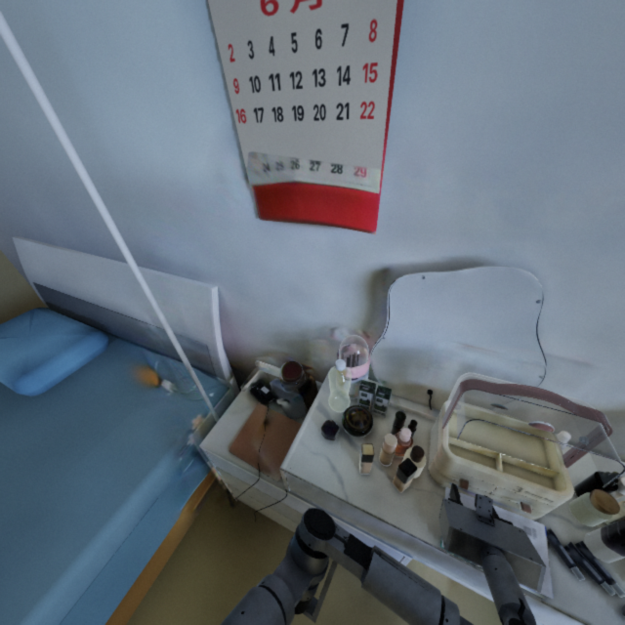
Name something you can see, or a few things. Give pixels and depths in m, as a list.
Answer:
- cream cosmetic organizer (507, 446): 0.668 m
- furniture (445, 559): 0.621 m
- dark cosmetic tube (580, 548): 0.589 m

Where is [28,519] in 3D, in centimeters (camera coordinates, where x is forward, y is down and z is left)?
(84.6, 66.4, 91.2)

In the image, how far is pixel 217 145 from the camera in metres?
0.714

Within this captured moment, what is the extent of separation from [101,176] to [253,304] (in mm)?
739

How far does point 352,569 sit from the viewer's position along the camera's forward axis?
1.259 feet

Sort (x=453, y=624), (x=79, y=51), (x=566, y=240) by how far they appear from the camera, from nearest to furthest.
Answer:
(x=453, y=624) < (x=566, y=240) < (x=79, y=51)

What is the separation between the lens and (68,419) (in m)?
1.121

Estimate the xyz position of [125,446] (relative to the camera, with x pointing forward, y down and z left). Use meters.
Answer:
(1.018, 0.519, 0.723)

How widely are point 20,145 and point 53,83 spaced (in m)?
0.473

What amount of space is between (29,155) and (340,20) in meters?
1.403

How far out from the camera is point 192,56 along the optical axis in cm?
60.9

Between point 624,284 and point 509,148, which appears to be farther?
point 624,284

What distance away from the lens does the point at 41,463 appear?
0.982m

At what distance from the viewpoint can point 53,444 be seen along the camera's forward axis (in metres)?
1.036

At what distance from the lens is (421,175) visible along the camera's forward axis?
0.553 m

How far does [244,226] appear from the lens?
833 millimetres

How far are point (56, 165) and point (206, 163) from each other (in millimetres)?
813

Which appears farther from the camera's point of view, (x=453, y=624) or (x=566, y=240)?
(x=566, y=240)
